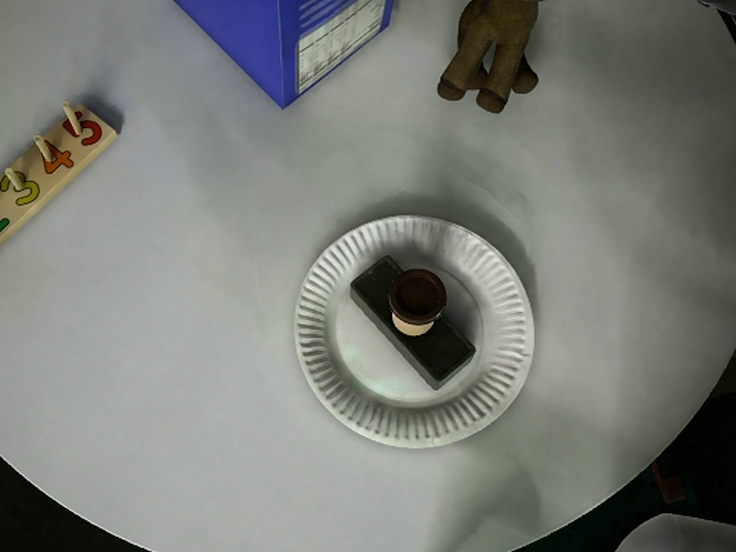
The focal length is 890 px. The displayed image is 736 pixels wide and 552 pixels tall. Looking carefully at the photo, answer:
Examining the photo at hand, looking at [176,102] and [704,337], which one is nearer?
[704,337]

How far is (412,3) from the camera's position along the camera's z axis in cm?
98.7

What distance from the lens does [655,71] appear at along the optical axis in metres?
0.971

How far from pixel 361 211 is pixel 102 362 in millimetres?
287

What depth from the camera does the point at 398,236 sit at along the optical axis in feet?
2.862

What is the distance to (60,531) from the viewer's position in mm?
1785

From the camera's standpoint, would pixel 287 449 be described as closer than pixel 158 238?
Yes

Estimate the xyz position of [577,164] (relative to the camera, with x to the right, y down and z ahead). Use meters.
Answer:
(0.218, -0.115, 0.925)

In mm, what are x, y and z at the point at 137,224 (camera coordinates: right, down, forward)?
(-227, -51, 875)

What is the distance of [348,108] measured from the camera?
93.4 centimetres

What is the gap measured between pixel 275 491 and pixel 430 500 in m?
0.138

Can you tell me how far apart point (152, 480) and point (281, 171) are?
32.6 cm

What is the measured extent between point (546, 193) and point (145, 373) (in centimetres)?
43.4

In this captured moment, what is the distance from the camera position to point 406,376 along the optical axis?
32.69 inches

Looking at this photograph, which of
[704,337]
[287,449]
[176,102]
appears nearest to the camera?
[287,449]

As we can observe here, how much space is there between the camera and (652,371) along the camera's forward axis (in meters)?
0.848

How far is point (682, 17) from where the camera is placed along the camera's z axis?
99.9cm
